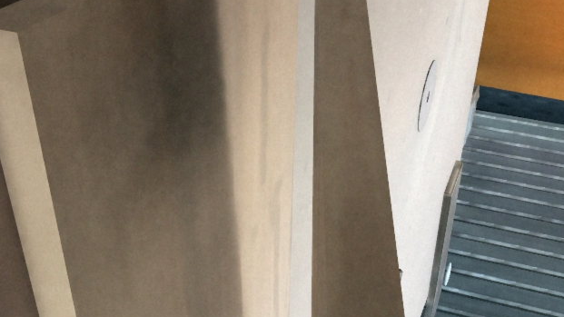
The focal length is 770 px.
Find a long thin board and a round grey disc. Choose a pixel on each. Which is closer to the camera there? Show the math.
Long thin board: pixel (454, 191), depth ~ 158.4 cm
Round grey disc: pixel (422, 112), depth ~ 99.7 cm
Comparison: 99.7 < 158.4
Answer: round grey disc
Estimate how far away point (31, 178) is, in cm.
14.8
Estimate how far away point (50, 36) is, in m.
0.14
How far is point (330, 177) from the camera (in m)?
0.12
